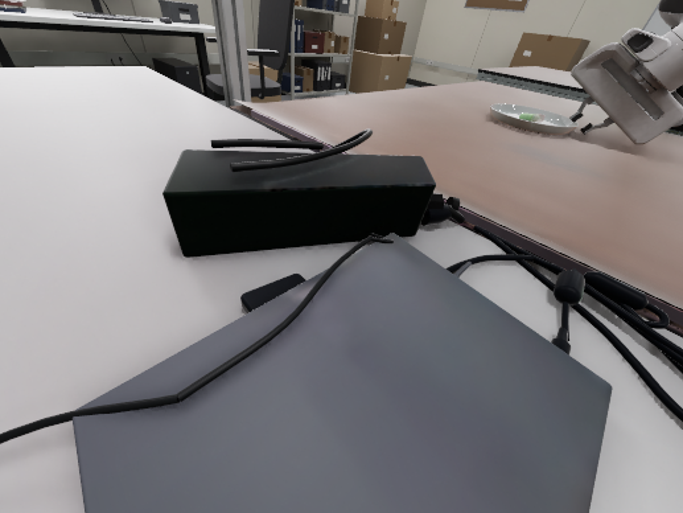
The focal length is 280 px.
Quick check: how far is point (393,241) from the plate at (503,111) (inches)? That's roughly 28.2 inches.
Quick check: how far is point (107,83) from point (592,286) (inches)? That's roughly 32.0 inches.
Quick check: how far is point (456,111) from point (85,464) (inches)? That's roughly 32.0 inches.
